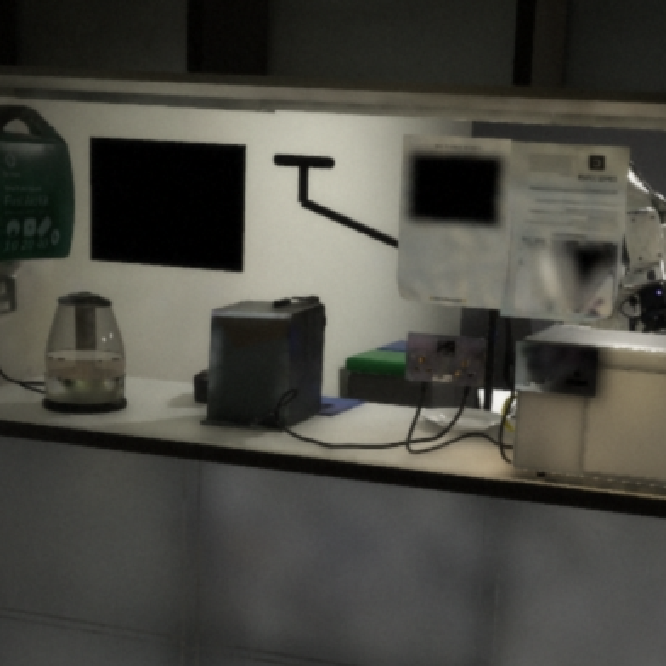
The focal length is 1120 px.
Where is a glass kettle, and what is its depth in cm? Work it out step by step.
Position in the image: (75, 384)
Opposite edges: (84, 292), (84, 414)
Size in pixels = 414 - 292 = 122 px
True size ≈ 25.4 cm
Distance = focal length · true size / size in pixels = 1120 · 25.4 / 122 = 233.2 cm
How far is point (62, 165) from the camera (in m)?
2.475
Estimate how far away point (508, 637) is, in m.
2.056
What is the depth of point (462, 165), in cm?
192.0
